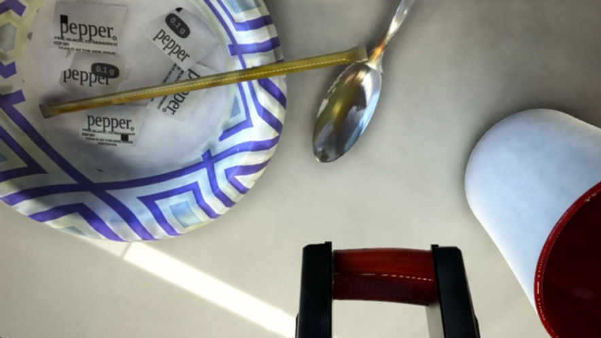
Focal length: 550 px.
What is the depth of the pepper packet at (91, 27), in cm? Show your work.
Physical span: about 3.1 cm
Opposite edges: (52, 22), (120, 31)
Apparent span = sqrt((120 - 52)^2 + (31 - 22)^2) = 69 px
Distance = focal length * physical span / apparent span = 550 * 3.1 / 69 = 24.7 cm
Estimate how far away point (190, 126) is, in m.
0.285
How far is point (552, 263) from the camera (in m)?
0.292
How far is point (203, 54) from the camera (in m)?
0.270
